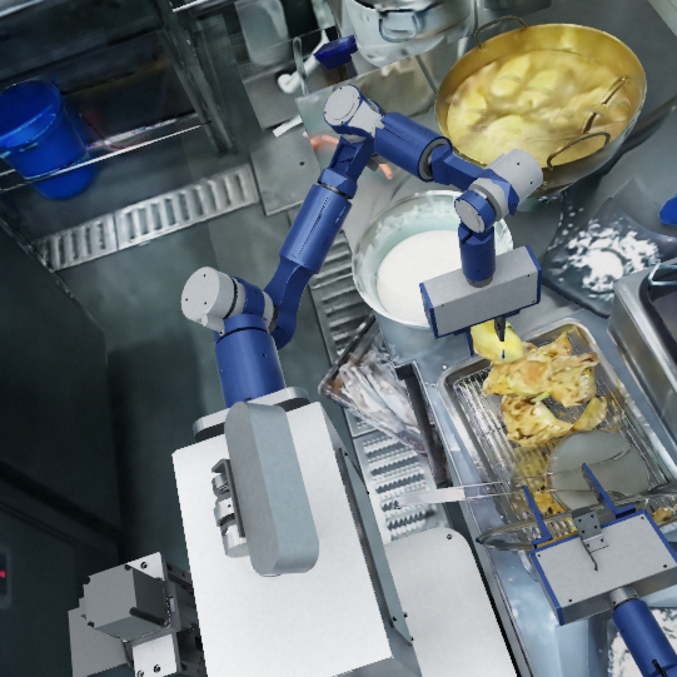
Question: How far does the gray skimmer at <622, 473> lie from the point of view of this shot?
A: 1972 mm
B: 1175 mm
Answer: B

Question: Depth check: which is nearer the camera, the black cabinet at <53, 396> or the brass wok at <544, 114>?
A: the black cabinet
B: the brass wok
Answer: B

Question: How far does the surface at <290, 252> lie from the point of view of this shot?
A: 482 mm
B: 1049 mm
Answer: B

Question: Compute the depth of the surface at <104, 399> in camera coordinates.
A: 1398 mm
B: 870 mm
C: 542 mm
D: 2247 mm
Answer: D

